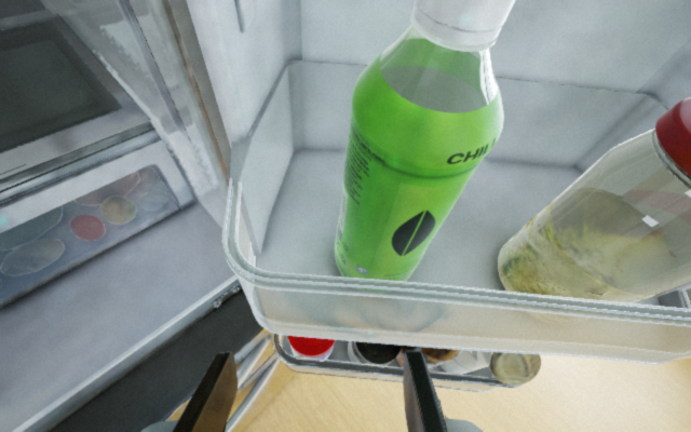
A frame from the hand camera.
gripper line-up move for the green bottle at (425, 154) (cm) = right by 4.0 / up by 8.5
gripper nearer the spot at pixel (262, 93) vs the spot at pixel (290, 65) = spot at pixel (262, 93)
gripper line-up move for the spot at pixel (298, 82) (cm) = left by 2.9 / up by 11.9
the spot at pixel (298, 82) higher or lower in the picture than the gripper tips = higher
